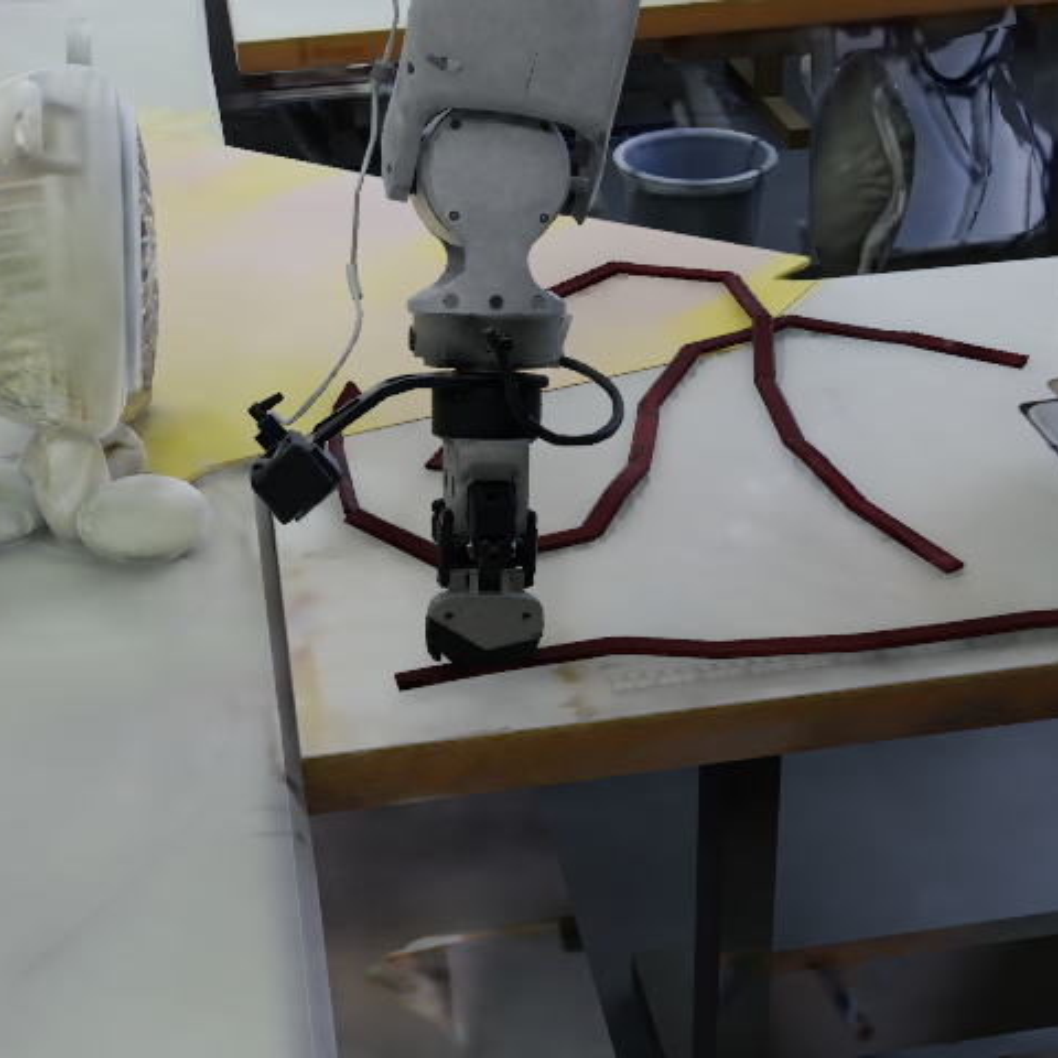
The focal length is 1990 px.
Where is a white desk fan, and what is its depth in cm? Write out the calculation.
Location: (73, 166)
Endpoints: (55, 535), (70, 17)
Apparent size = √((70 − 55)² + (535 − 17)²) = 518 px
Actual size ≈ 31.8 cm
Distance from the camera = focal length × actual size ÷ apparent size = 1990 × 31.8 ÷ 518 = 122.2 cm
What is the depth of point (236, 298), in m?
1.523
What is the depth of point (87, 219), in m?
1.112
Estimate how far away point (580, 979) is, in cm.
125.7
